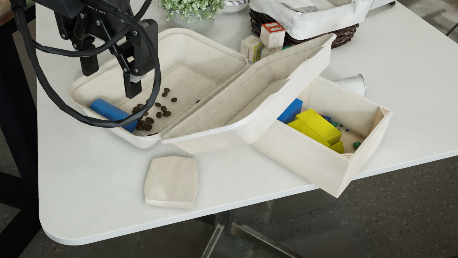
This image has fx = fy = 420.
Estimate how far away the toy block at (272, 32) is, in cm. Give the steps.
Actual size: about 4.5 cm
Edges: (270, 48), (274, 22)
Size in the image = sqrt((274 - 270)^2 + (48 - 22)^2) = 26 px
Depth = focal length * actual size / size in the image = 420 * 4.5 / 26 = 72.7 cm
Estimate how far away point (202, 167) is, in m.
0.518
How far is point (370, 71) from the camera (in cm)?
71.2
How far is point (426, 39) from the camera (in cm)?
81.2
